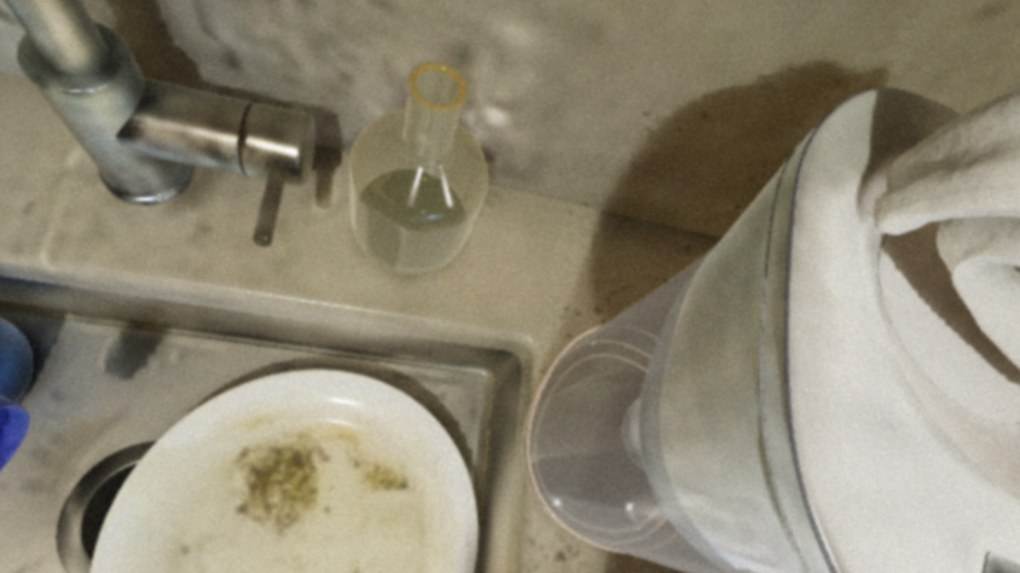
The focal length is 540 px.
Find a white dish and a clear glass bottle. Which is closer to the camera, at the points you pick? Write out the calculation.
White dish: at (317, 549), depth ≈ 42.9 cm
Clear glass bottle: at (404, 156), depth ≈ 28.9 cm
Compare the depths: 28.9 < 42.9
Closer to the camera: clear glass bottle
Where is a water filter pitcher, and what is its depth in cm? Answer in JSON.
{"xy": [684, 471], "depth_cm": 17.6}
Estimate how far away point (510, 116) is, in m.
0.34
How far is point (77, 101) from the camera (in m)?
0.25
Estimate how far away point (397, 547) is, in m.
0.45
